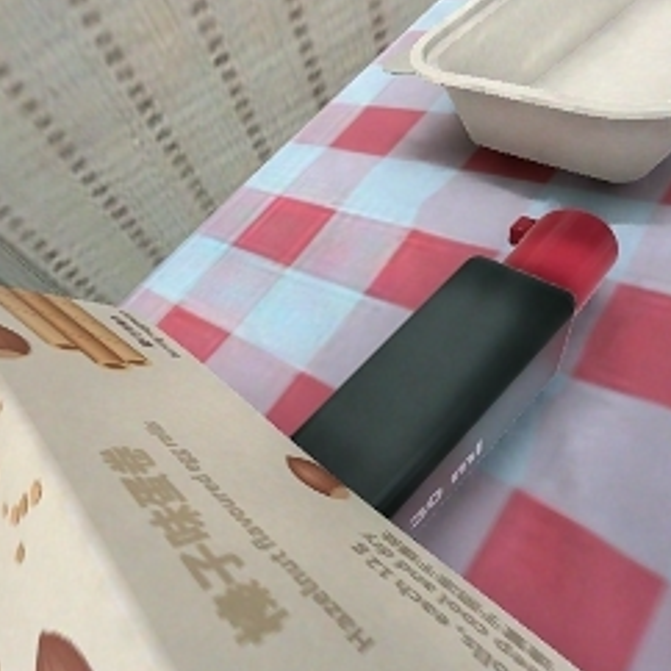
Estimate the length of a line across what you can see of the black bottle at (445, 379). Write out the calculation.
True span ≈ 4.3 cm
Edge pixels: (392, 333), (507, 432)
Span in the image = √((507 - 392)² + (432 - 333)²) = 152 px
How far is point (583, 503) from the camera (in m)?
0.108
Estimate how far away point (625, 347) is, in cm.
12.5
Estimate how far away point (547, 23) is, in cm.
19.5
